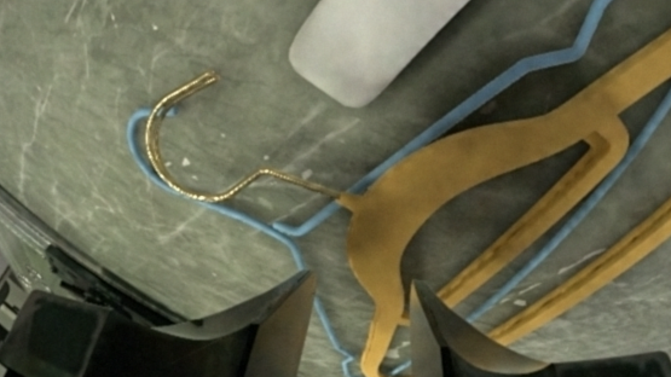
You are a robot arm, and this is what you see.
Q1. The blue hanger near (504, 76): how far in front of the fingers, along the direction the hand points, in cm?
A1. 1.7 centimetres

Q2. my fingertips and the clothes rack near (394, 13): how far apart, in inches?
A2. 3.9 inches

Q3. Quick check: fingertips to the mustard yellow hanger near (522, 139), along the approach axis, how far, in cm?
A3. 1.0 centimetres

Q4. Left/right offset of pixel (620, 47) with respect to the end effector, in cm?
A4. right by 8.8 centimetres

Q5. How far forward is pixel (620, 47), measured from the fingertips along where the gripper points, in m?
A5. 0.028 metres

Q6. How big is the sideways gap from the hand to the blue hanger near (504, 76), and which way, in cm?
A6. right by 4.4 centimetres

